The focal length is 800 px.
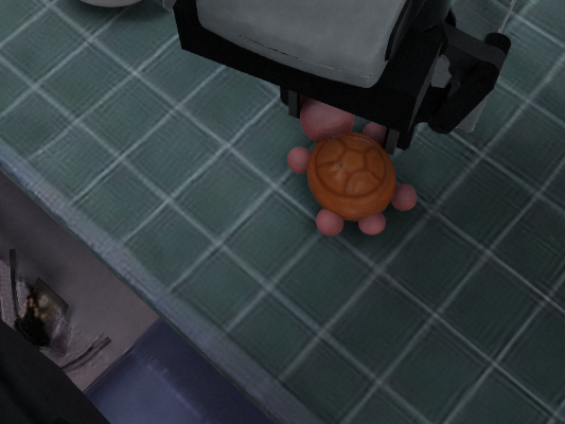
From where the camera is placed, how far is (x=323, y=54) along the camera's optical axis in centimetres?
24.6

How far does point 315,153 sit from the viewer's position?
437 millimetres

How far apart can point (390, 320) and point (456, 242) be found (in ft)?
0.195

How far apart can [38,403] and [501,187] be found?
280 millimetres

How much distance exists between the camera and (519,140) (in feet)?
1.546

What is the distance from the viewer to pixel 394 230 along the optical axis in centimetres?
44.9

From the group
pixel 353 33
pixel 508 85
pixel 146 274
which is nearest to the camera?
pixel 353 33

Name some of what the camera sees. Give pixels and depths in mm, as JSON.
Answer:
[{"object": "orange turtle toy", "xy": [354, 180], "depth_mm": 418}]

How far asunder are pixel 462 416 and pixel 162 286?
0.172 metres

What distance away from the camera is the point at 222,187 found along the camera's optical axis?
461 mm

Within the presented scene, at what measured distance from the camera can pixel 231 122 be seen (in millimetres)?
478

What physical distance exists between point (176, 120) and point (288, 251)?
0.107 metres

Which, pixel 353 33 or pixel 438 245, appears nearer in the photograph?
pixel 353 33

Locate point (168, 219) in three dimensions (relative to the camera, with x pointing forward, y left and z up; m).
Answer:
(0.453, 0.065, -0.005)

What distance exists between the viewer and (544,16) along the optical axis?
1.659 ft

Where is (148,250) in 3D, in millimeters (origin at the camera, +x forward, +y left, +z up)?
(446, 74, -22)

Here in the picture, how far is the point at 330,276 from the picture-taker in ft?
1.441

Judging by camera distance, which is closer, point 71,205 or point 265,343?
point 265,343
